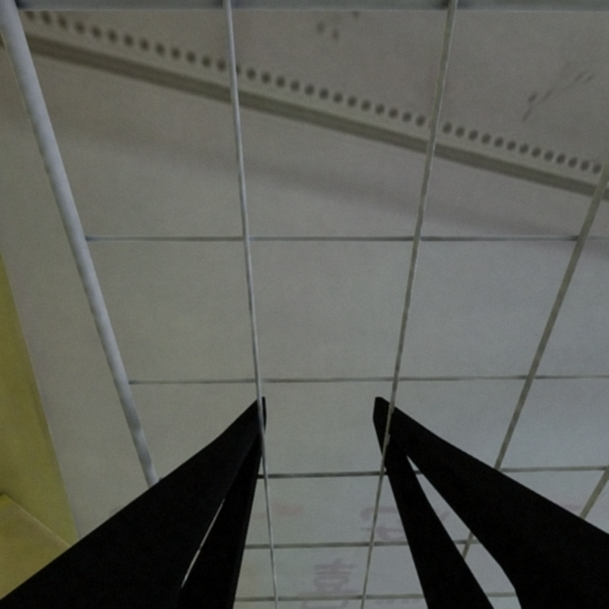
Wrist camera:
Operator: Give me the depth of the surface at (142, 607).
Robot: Looks like 0.025 metres.
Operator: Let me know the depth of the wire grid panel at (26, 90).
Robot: It's roughly 0.045 metres from the lens.
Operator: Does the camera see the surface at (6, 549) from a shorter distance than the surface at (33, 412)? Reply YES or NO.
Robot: YES
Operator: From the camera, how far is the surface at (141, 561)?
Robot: About 0.029 metres from the camera.
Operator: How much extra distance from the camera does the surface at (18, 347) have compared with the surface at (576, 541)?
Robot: Roughly 0.148 metres farther from the camera.
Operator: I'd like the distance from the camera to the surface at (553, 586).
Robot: 0.028 metres or so.
